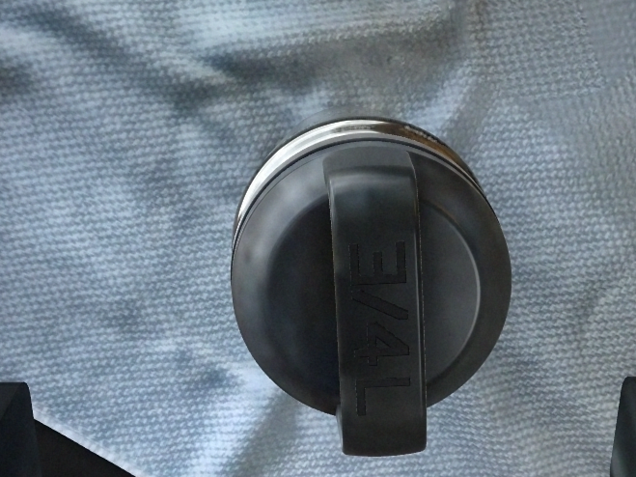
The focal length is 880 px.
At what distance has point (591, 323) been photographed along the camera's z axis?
1.594 feet

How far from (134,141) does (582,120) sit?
23.8cm

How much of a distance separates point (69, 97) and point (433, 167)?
28.9 cm

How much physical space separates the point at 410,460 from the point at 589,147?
19.9 cm

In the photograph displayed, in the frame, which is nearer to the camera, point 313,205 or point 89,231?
point 313,205

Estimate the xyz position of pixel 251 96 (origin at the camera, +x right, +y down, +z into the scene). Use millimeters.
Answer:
(-35, -75, 465)

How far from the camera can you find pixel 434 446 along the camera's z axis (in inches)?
19.56

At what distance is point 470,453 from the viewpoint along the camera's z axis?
0.50 meters

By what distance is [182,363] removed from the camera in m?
0.49

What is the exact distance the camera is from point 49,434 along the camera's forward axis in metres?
0.50

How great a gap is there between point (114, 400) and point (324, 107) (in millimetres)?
200

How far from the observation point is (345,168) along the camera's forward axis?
20.0 cm

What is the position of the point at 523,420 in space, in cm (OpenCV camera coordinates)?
(11.5, 10.2, 49.1)

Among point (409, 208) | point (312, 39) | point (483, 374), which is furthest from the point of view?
point (483, 374)

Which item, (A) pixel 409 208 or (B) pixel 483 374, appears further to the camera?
(B) pixel 483 374

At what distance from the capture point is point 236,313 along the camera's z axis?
234 millimetres

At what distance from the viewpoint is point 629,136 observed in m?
0.47

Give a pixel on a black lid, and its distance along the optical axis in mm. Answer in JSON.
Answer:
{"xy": [379, 220], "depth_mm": 191}
